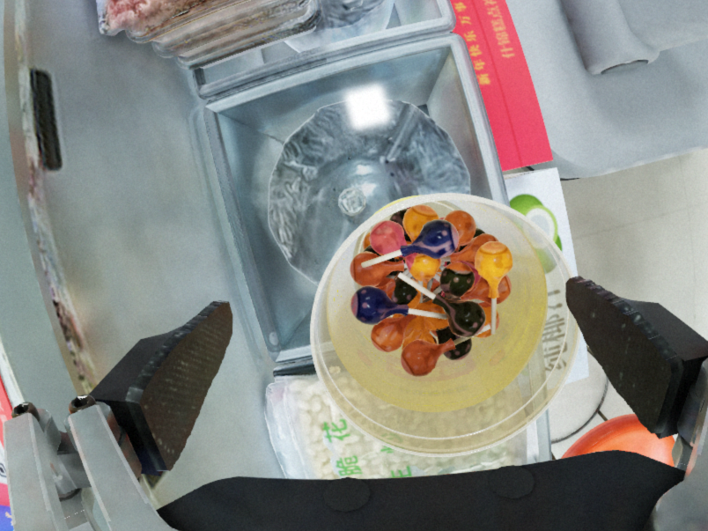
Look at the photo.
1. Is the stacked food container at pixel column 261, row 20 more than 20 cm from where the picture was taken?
Yes
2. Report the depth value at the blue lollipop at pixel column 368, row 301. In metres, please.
0.274 m
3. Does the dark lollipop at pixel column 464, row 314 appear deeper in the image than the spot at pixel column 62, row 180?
Yes
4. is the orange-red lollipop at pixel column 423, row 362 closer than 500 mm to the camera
Yes
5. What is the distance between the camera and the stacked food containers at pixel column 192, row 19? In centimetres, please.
27.5 cm
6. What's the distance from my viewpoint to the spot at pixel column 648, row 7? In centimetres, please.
49.4 cm
